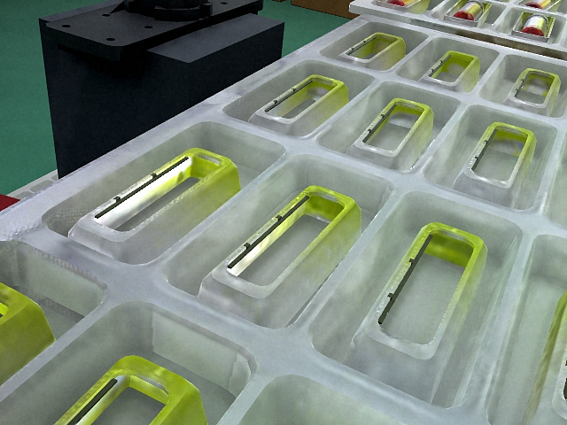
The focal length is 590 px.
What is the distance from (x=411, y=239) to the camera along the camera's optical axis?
239mm

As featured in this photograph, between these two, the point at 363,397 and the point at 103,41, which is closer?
the point at 363,397

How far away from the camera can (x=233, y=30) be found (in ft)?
1.57

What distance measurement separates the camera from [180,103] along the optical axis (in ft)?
1.40

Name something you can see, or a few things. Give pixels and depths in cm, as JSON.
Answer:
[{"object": "empty case", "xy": [171, 390], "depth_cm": 14.5}]

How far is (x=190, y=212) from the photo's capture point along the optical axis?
22.1cm

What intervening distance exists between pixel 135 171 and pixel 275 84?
119mm

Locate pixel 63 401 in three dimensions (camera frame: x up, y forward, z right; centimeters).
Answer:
(-4.9, 15.4, -5.7)

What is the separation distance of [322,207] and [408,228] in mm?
36

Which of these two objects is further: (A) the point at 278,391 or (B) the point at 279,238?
(B) the point at 279,238

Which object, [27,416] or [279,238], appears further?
[279,238]

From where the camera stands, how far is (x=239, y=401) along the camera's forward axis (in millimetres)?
143

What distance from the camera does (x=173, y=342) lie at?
6.64 inches

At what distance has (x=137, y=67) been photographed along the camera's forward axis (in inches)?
16.93

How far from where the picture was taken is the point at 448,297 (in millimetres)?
211

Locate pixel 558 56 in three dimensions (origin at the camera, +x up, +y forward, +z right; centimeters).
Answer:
(11.0, 41.9, 19.4)

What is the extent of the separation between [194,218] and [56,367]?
0.09 m

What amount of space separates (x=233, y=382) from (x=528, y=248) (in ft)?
0.38
